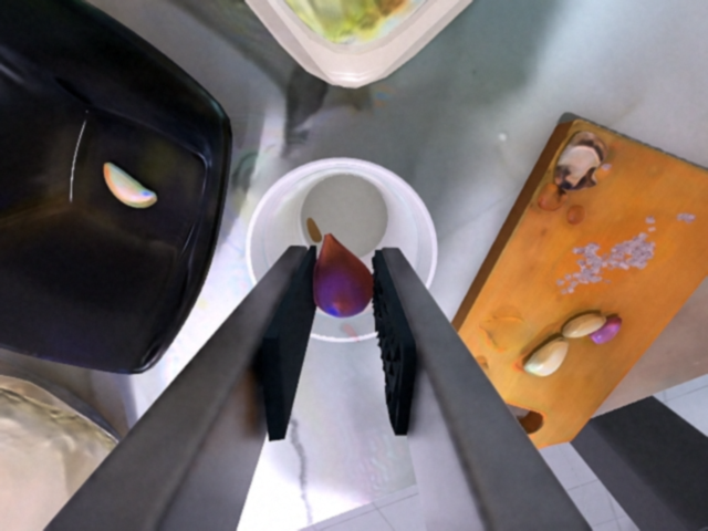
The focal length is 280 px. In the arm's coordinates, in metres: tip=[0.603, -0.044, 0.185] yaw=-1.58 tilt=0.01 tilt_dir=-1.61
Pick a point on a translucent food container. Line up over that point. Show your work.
Translucent food container: at (406, 40)
Going straight down, the gripper lands at: (346, 224)
Gap right in the picture ≈ 0.017 m
Gap up in the picture ≈ 0.067 m
Picture right, in the arm's axes = (cos(yaw), sin(yaw)) = (cos(-1.58), sin(-1.58)) = (-0.009, -1.000)
Picture up, in the arm's axes = (-sin(yaw), cos(yaw)) = (1.000, -0.009)
Move = gap right * picture right + gap up * picture up = 0.017 * (-0.009, -1.000) + 0.067 * (1.000, -0.009) = (0.067, -0.018) m
Target = tip + move = (0.603, -0.044) + (0.067, -0.018) = (0.670, -0.062) m
Distance to move = sqrt(0.067^2 + (-0.018)^2) = 0.069 m
Already lined up (within 0.02 m)? 0.069 >= 0.02, so no
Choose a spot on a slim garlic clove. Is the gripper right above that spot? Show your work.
Slim garlic clove: at (586, 326)
Going straight down, the gripper lands at: (346, 224)
Gap right in the picture ≈ 0.157 m
Gap up in the picture ≈ -0.061 m
Picture right, in the arm's axes = (cos(yaw), sin(yaw)) = (cos(-1.58), sin(-1.58)) = (-0.009, -1.000)
Picture up, in the arm's axes = (-sin(yaw), cos(yaw)) = (1.000, -0.009)
Move = gap right * picture right + gap up * picture up = 0.157 * (-0.009, -1.000) + (-0.061) * (1.000, -0.009) = (-0.062, -0.156) m
Target = tip + move = (0.603, -0.044) + (-0.062, -0.156) = (0.541, -0.200) m
Distance to move = sqrt((-0.062)^2 + (-0.156)^2) = 0.168 m
Lined up (within 0.02 m)? 0.168 >= 0.02, so no
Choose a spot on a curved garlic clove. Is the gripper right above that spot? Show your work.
Curved garlic clove: at (122, 188)
Going straight down, the gripper lands at: (346, 224)
Gap right in the picture ≈ -0.125 m
Gap up in the picture ≈ 0.020 m
Picture right, in the arm's axes = (cos(yaw), sin(yaw)) = (cos(-1.58), sin(-1.58)) = (-0.009, -1.000)
Picture up, in the arm's axes = (-sin(yaw), cos(yaw)) = (1.000, -0.009)
Move = gap right * picture right + gap up * picture up = -0.125 * (-0.009, -1.000) + 0.020 * (1.000, -0.009) = (0.021, 0.125) m
Target = tip + move = (0.603, -0.044) + (0.021, 0.125) = (0.624, 0.081) m
Distance to move = sqrt(0.021^2 + 0.125^2) = 0.127 m
Lined up (within 0.02 m)? 0.127 >= 0.02, so no
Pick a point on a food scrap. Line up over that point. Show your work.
Food scrap: at (586, 162)
Going straight down, the gripper lands at: (346, 224)
Gap right in the picture ≈ 0.129 m
Gap up in the picture ≈ 0.038 m
Picture right, in the arm's axes = (cos(yaw), sin(yaw)) = (cos(-1.58), sin(-1.58)) = (-0.009, -1.000)
Picture up, in the arm's axes = (-sin(yaw), cos(yaw)) = (1.000, -0.009)
Move = gap right * picture right + gap up * picture up = 0.129 * (-0.009, -1.000) + 0.038 * (1.000, -0.009) = (0.037, -0.129) m
Target = tip + move = (0.603, -0.044) + (0.037, -0.129) = (0.640, -0.173) m
Distance to move = sqrt(0.037^2 + (-0.129)^2) = 0.134 m
Already lined up (within 0.02 m)? 0.134 >= 0.02, so no
